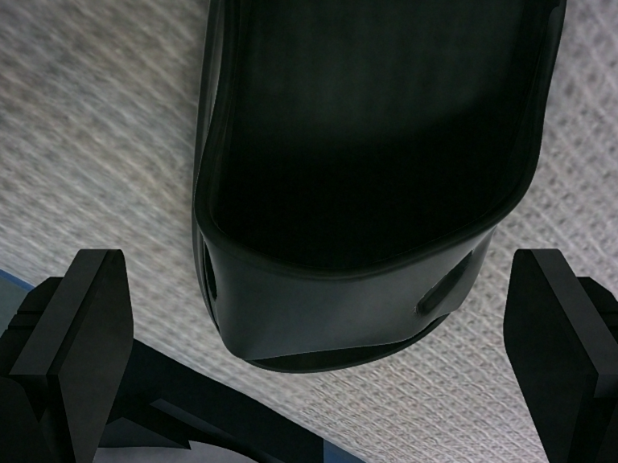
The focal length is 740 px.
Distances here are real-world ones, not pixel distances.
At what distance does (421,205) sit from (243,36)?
97 millimetres

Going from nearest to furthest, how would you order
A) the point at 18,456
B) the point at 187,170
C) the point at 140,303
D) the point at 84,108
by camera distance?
the point at 18,456
the point at 84,108
the point at 187,170
the point at 140,303

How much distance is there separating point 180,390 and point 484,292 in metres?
0.18

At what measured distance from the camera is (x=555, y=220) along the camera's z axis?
0.969 feet

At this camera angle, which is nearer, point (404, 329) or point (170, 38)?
point (170, 38)

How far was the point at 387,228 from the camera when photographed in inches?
11.14

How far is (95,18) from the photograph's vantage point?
22.9 centimetres

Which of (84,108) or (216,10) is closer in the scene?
(216,10)

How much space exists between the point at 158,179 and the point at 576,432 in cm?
20.4

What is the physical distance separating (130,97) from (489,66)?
0.12 metres

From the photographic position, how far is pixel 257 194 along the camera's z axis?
0.26 m

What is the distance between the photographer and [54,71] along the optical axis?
0.24 m

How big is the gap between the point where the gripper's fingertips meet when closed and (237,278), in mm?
90

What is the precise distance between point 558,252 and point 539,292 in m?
0.01

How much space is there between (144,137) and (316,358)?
0.13 metres

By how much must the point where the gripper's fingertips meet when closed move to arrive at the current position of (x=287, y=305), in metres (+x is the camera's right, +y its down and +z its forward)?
(-0.008, 0.013, 0.093)

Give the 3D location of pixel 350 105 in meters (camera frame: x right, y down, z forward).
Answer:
(0.013, -0.041, 0.238)

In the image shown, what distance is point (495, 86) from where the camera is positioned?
9.21 inches

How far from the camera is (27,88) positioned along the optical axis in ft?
0.81

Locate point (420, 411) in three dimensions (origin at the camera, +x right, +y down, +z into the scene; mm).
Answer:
(61, 99, 404)

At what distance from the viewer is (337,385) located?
38.3 centimetres

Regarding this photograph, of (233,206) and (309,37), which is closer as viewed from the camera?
(309,37)

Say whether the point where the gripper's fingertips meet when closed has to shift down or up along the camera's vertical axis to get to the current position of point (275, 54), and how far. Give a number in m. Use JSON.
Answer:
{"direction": "up", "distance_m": 0.065}

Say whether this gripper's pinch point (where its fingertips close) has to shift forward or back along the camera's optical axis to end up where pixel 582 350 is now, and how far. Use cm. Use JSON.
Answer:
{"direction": "back", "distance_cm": 3.4}

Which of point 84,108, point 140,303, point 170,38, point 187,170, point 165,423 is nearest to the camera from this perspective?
point 170,38

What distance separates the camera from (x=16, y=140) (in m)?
0.26

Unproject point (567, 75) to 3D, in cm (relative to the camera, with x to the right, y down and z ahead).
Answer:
(8.6, -5.2, 24.4)
